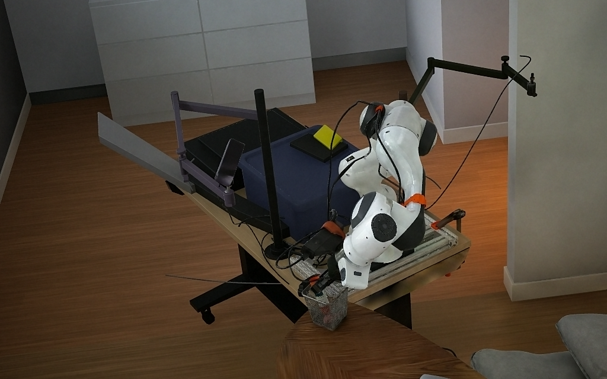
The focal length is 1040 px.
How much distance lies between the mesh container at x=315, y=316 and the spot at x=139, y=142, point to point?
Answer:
5.4 ft
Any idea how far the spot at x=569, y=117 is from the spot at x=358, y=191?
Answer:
3.9 ft
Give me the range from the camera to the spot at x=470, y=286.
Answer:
14.8 ft
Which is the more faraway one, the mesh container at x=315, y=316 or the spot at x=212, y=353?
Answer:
The spot at x=212, y=353
